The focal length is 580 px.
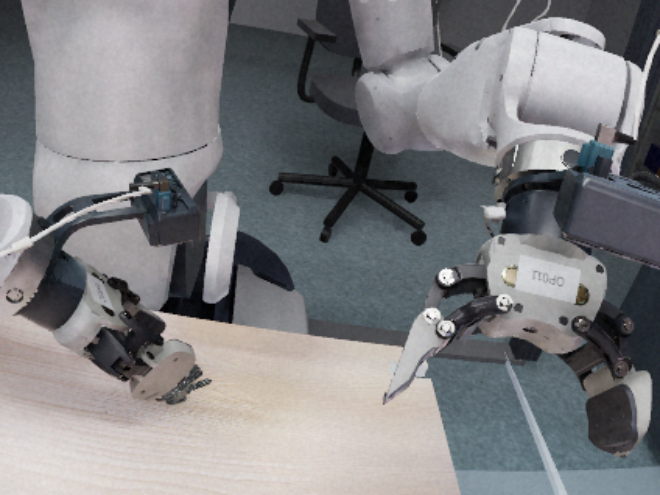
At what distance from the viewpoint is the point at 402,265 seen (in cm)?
199.2

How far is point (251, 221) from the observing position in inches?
80.49

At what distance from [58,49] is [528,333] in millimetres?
496

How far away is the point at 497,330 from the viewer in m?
0.30

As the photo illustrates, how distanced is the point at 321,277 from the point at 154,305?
47.17 inches

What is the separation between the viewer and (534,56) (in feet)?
1.12

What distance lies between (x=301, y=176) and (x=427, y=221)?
0.55 meters

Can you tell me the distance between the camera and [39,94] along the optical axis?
21.78 inches

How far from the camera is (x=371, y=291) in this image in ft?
5.96

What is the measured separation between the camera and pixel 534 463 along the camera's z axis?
129.3 cm

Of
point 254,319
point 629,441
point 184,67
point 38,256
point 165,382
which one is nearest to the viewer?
point 629,441

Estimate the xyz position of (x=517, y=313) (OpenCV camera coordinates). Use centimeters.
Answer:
(9.8, 3.5, 29.2)

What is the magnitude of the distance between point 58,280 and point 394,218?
1.99 metres

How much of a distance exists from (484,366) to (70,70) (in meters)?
1.39

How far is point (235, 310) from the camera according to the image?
101.0cm

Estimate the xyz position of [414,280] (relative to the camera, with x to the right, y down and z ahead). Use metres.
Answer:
(0.284, 0.113, 1.921)

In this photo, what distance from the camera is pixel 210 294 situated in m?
0.69

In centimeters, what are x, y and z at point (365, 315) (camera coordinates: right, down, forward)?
(10.3, 20.1, 170.3)

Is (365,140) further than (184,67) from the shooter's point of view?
Yes

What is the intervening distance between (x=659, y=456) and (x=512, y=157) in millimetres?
1449

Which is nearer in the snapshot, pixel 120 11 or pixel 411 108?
pixel 120 11

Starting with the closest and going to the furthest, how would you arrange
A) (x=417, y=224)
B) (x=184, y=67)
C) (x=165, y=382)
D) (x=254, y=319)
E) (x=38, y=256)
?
(x=38, y=256), (x=165, y=382), (x=184, y=67), (x=254, y=319), (x=417, y=224)

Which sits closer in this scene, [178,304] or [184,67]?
[184,67]
